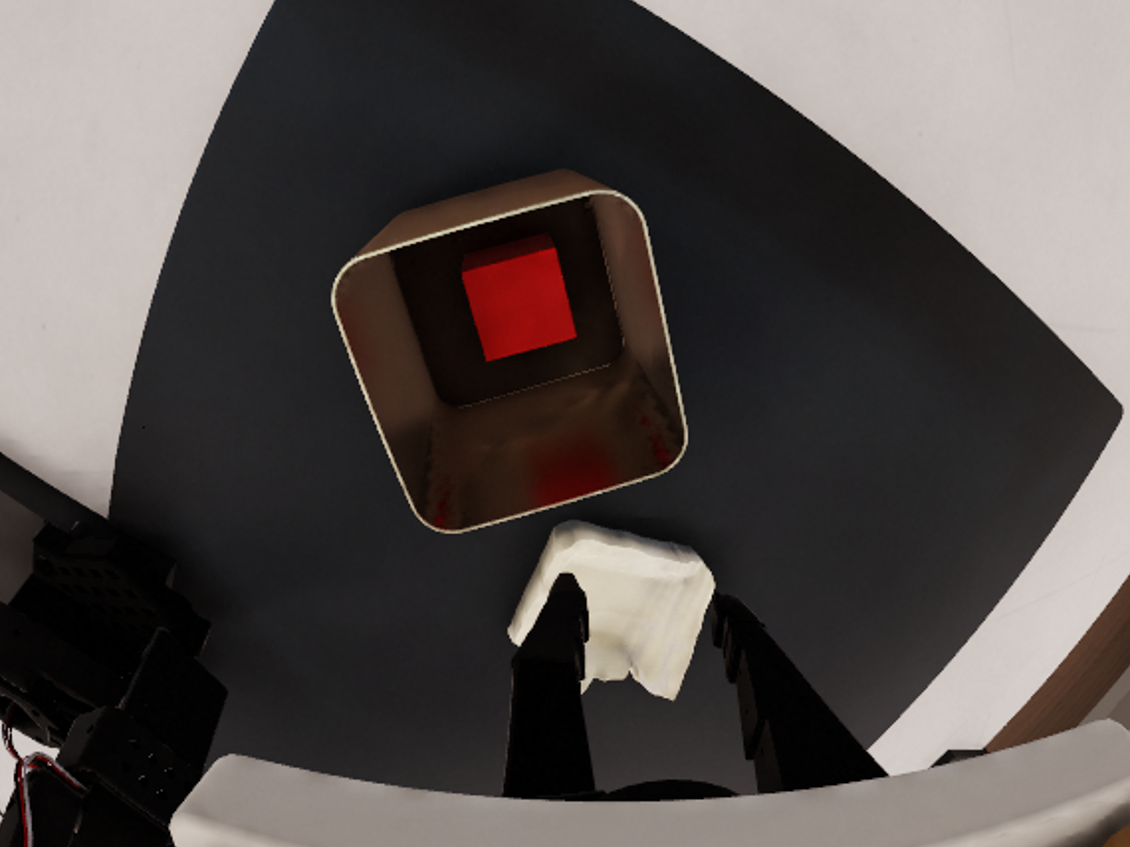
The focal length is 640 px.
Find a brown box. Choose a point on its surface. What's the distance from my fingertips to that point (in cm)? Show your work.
Where the fingertips would meet: pixel (654, 599), depth ≈ 14.0 cm
Brown box: pixel (619, 427), depth ≈ 19.3 cm
Ahead = object depth − fingertip depth = 19.3 − 14.0 = 5.3 cm
Right of the fingertips ≈ -0.9 cm
Down from the fingertips ≈ -3.4 cm
Distance = √(ahead² + right² + down²) = √(5.3² + (-0.9)² + (-3.4)²) = 6.4 cm
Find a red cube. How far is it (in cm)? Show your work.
Location: (520, 322)
Edges: (472, 308), (564, 284)
Apparent size = √((564 − 472)² + (308 − 284)²) = 95 px
Physical size ≈ 2.9 cm
Depth = focal length × physical size ÷ apparent size = 640 × 2.9 ÷ 95 = 19.5 cm
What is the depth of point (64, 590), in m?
0.184
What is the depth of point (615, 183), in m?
0.219
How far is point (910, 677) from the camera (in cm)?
35.6
